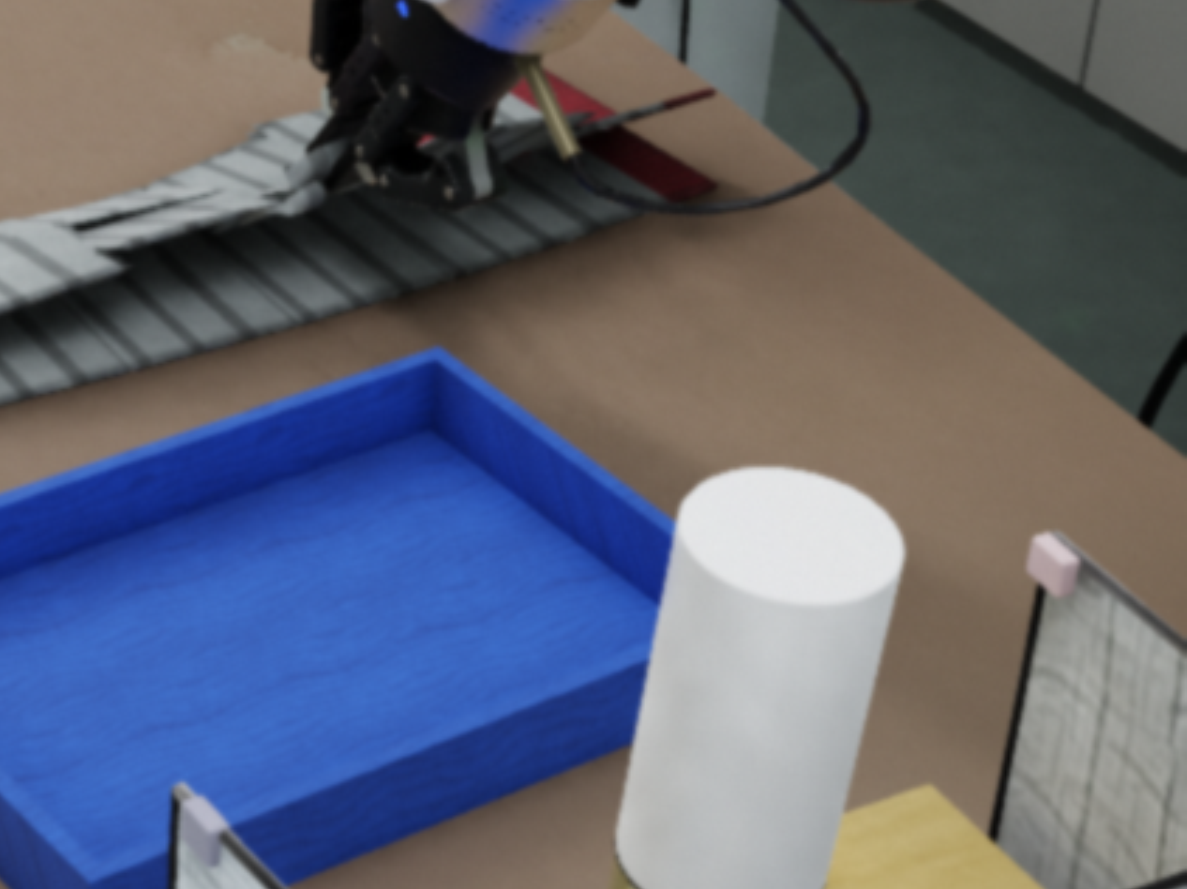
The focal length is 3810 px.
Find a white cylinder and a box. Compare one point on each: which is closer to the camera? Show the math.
White cylinder: pixel (715, 831), depth ≈ 102.2 cm
Box: pixel (209, 617), depth ≈ 149.9 cm
Compare the depths: 102.2 < 149.9
Closer: white cylinder
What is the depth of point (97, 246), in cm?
164.7
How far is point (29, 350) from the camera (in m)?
1.66
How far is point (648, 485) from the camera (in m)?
1.60
